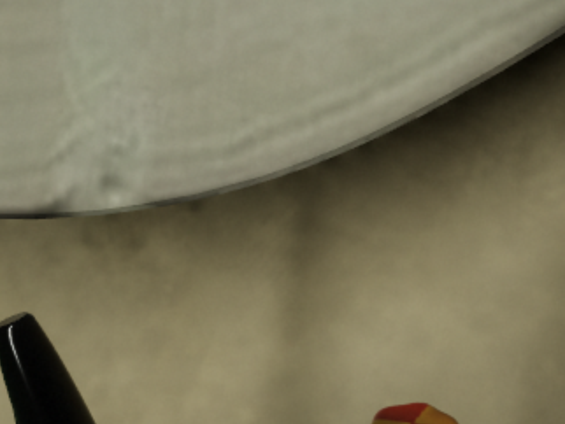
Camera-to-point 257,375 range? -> about 22.8 cm
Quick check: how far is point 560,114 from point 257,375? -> about 7.7 cm
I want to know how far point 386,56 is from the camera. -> about 17.6 cm
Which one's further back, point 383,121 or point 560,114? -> point 560,114
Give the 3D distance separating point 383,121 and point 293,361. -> about 6.8 cm
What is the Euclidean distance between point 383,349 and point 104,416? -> about 6.0 cm
